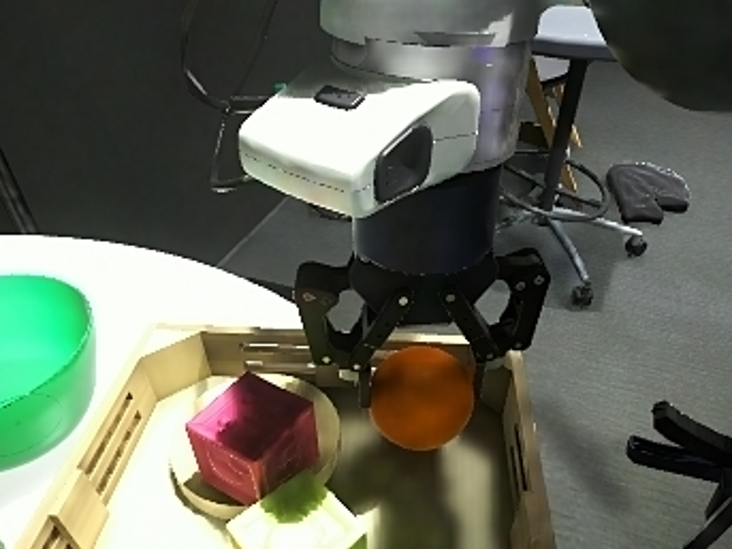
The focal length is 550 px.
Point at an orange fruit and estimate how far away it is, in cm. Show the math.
Position in the image: (436, 409)
Endpoints: (421, 346), (421, 450)
Size in pixels = 450 - 346 = 104 px
Physical size: about 6.6 cm
Distance = focal length * physical size / size in pixels = 550 * 6.6 / 104 = 34.9 cm
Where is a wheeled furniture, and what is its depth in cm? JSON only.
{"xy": [583, 43], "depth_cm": 136.1}
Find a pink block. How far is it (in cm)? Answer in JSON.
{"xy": [280, 430], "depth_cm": 30.9}
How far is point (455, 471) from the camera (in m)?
0.38
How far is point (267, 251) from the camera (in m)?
1.89
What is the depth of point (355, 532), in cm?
28.3
